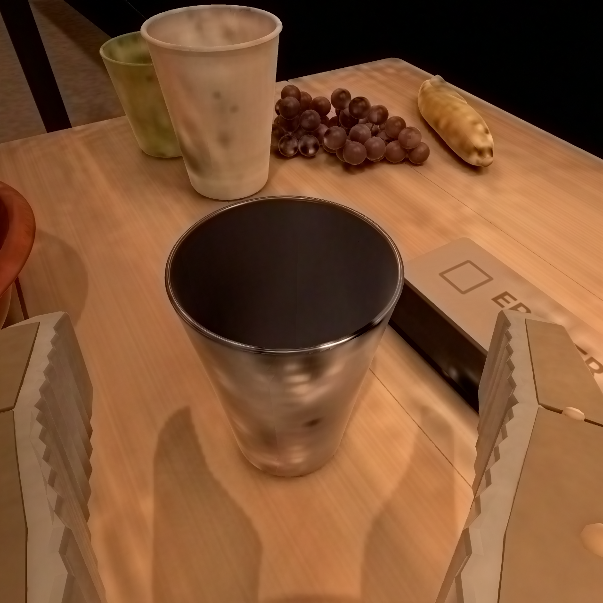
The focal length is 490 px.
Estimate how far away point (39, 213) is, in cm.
34.8
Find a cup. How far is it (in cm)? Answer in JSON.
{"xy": [270, 296], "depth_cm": 20.5}
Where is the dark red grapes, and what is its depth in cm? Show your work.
Pixel: (349, 139)
Edge pixels: (276, 117), (421, 135)
Apparent size = √((421 - 276)² + (135 - 117)²) = 146 px
True size ≈ 11.8 cm
Depth = focal length × true size / apparent size = 490 × 11.8 / 146 = 39.6 cm
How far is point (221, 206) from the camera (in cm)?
35.5
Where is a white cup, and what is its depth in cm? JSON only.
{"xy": [208, 116], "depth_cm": 30.4}
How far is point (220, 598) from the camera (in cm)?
17.9
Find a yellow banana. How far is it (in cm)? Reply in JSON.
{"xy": [464, 119], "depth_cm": 38.8}
